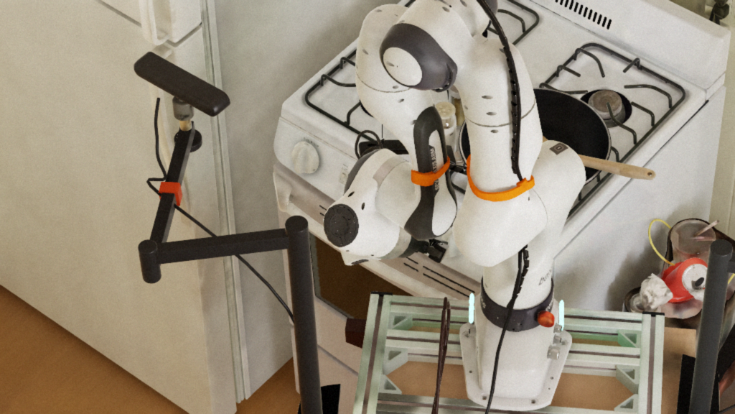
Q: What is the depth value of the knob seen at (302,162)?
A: Around 13.4 ft.
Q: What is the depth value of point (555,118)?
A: Somewhere near 13.1 ft.
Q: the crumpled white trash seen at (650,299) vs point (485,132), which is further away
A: My answer is the crumpled white trash seen at (650,299).
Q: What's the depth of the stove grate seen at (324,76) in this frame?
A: Somewhere near 13.5 ft.
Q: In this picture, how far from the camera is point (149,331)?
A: About 15.2 ft from the camera.
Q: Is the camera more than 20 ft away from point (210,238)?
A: Nope.
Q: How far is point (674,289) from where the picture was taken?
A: It's about 13.4 ft away.
